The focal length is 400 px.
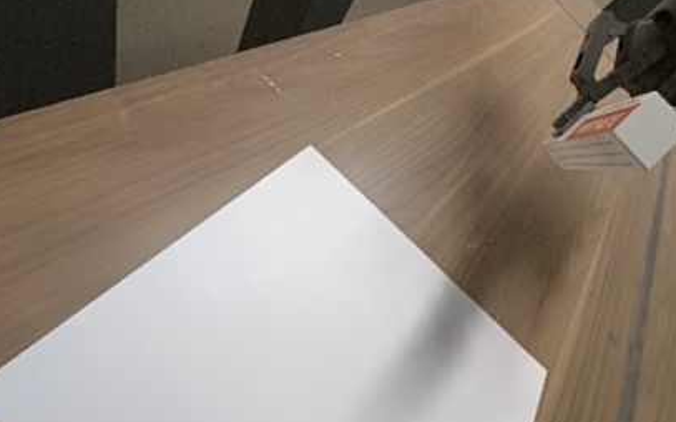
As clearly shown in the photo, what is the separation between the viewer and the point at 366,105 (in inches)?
15.39

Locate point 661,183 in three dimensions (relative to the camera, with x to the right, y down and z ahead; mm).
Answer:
(546, -42, 560)

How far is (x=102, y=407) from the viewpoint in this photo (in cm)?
24.9

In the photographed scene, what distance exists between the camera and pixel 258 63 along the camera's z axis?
365mm

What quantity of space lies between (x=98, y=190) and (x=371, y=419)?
0.709 ft

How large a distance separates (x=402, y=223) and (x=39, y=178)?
232mm

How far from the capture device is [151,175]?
0.983ft

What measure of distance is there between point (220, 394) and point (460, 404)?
160mm

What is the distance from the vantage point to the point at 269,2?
885mm

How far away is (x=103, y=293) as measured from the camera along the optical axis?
0.879 ft

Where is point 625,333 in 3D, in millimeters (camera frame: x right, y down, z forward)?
(309, 130, 390)

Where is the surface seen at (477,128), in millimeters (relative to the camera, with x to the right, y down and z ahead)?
(169, -99, 440)

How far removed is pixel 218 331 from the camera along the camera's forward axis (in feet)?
0.904

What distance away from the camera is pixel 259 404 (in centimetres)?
26.8

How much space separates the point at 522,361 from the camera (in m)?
0.334

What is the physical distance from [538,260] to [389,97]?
0.755 ft

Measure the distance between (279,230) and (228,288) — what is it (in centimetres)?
4.9
